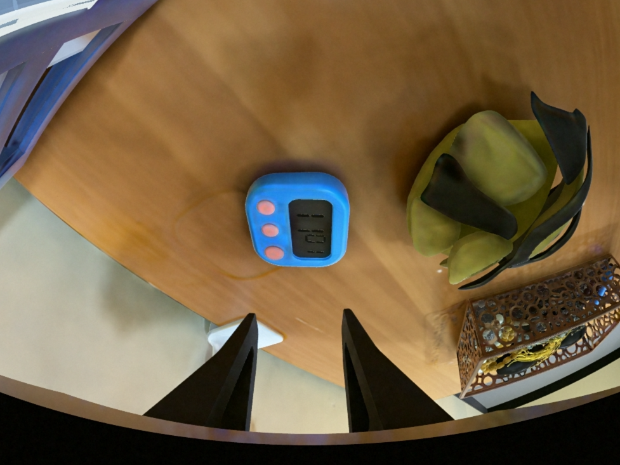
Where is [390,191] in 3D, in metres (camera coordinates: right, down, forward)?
(0.049, -0.025, 0.185)

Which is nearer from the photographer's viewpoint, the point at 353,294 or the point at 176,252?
the point at 176,252

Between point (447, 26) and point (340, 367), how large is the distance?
391 millimetres

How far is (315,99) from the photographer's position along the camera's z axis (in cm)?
14.4

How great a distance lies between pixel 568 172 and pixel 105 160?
247 millimetres

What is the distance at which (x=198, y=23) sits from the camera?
0.11 m

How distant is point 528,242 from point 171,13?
7.48 inches

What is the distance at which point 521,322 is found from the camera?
9.12 inches

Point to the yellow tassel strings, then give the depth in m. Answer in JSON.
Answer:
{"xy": [543, 350], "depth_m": 0.299}

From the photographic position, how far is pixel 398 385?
7.9 cm

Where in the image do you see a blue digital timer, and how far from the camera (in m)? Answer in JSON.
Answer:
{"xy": [308, 207], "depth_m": 0.175}

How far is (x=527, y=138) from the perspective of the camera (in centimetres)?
11.9

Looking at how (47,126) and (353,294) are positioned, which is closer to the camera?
(47,126)

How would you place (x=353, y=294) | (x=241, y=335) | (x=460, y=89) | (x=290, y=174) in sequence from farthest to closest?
1. (x=353, y=294)
2. (x=290, y=174)
3. (x=460, y=89)
4. (x=241, y=335)

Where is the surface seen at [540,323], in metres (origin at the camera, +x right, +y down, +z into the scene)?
(0.260, 0.102, 0.269)

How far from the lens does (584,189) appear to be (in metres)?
0.09

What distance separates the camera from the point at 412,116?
14.9 cm

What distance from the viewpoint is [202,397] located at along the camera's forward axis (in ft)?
0.25

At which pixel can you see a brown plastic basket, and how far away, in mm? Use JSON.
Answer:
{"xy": [473, 304], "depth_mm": 278}

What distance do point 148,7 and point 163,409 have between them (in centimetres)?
16.0
